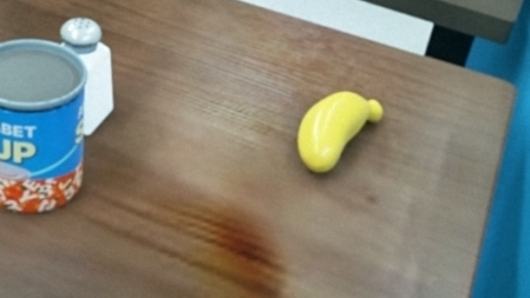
the soup can at (49, 62) → the yellow banana at (340, 121) length - 8.0 inches
width of the yellow banana in scene - 1.3 inches
camera depth of the soup can at (49, 62) - 20.7 inches
